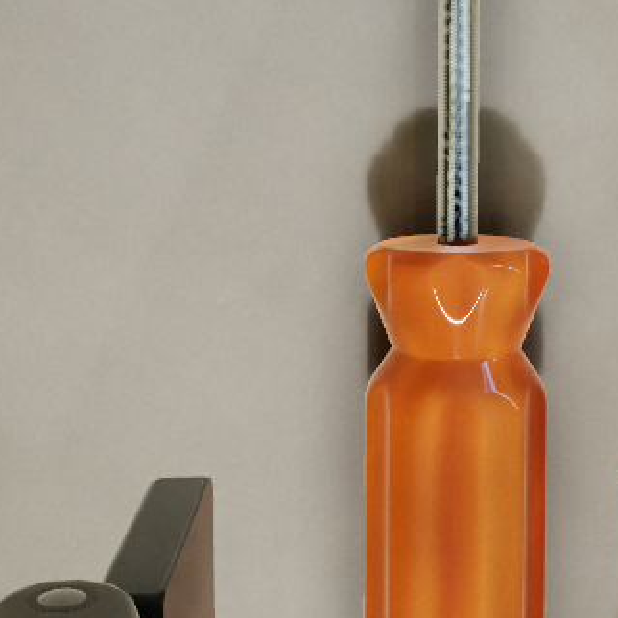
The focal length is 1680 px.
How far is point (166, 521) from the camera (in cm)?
16.5
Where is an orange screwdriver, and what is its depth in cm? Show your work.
Pixel: (465, 398)
Endpoints: (366, 254), (548, 255)
Size in the image = sqrt((548 - 366)^2 + (255 - 254)^2) = 182 px
Actual size: about 2.9 cm
Distance from the camera = focal length * actual size / size in the image = 1680 * 2.9 / 182 = 26.8 cm
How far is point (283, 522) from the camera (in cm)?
29.6
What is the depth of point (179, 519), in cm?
16.6
